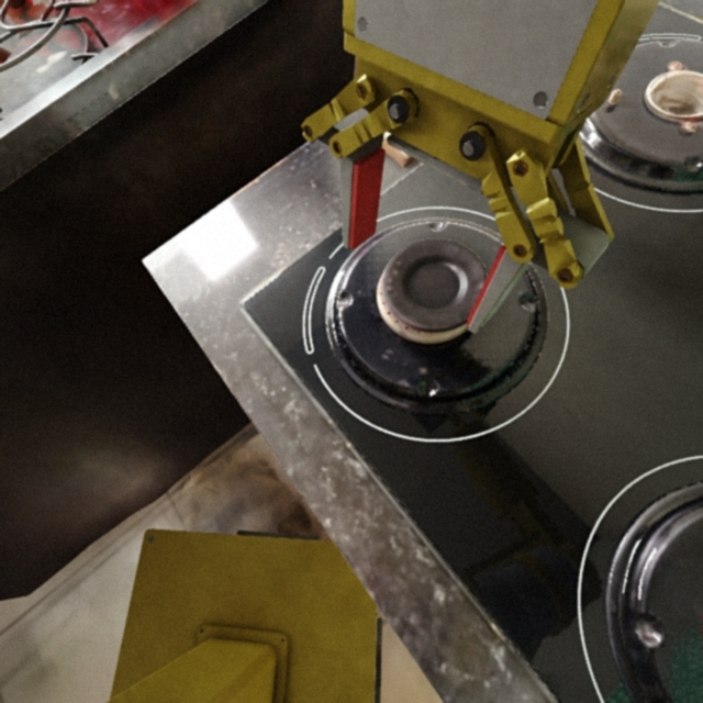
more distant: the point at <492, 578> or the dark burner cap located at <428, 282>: the dark burner cap located at <428, 282>
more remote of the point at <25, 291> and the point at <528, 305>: the point at <25, 291>
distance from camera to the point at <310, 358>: 12.1 inches
